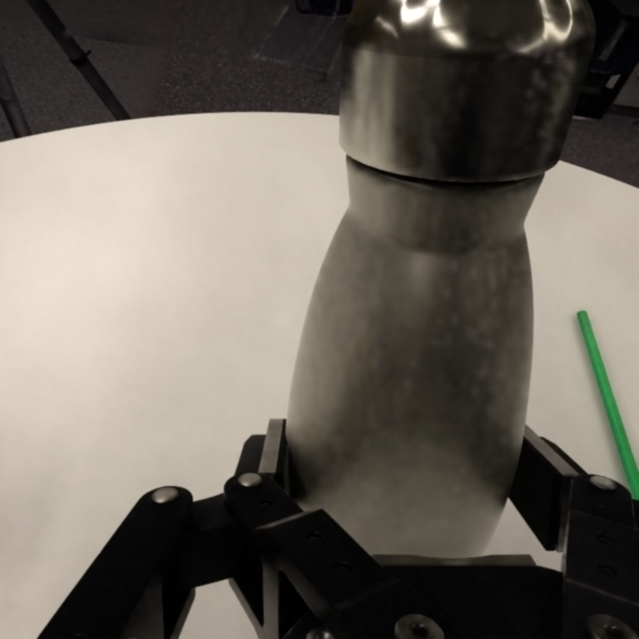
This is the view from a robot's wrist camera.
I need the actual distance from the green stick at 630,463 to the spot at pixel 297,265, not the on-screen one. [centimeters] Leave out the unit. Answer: 27.6
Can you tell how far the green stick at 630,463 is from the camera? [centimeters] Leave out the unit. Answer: 31.2
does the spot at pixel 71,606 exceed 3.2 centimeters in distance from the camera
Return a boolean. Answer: true
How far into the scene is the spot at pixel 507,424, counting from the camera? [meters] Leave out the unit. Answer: 0.109
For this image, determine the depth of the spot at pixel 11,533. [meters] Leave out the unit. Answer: 0.245
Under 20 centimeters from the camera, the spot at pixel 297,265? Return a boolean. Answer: false
